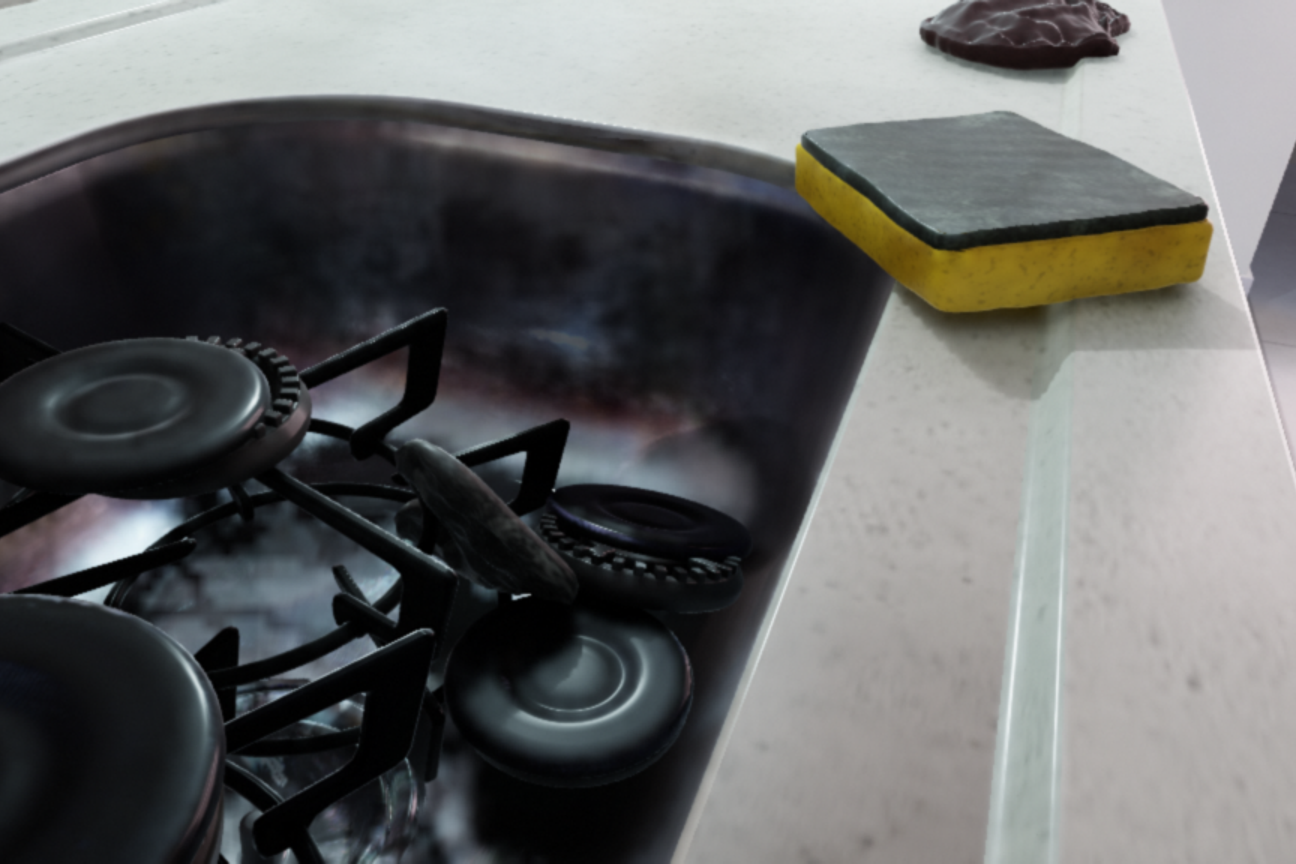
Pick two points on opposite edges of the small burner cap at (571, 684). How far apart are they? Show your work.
True span ≈ 7.2 cm
Opposite edges: (444, 684), (693, 684)
Apparent span = 693 − 444 = 249 px
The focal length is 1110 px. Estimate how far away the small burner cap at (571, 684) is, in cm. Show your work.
Depth = focal length × true span / apparent span = 1110 × 7.2 / 249 = 32.1 cm
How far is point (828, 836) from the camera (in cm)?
15.3
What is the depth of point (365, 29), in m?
0.548
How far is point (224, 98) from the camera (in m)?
0.439
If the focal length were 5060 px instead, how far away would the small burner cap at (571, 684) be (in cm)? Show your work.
Depth = focal length × true span / apparent span = 5060 × 7.2 / 249 = 146.3 cm
